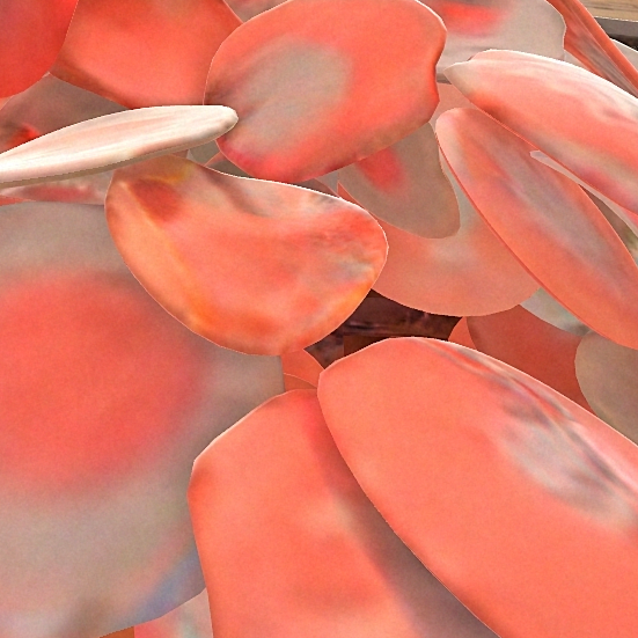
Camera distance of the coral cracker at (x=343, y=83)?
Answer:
It's about 13 cm away.
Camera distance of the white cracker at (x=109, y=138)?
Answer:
It's about 11 cm away.
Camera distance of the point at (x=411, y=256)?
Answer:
It's about 18 cm away.
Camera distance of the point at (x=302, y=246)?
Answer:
It's about 9 cm away.
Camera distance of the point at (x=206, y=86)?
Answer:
It's about 15 cm away.
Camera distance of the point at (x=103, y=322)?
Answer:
It's about 8 cm away.
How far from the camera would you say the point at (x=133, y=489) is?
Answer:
Somewhere near 7 cm.
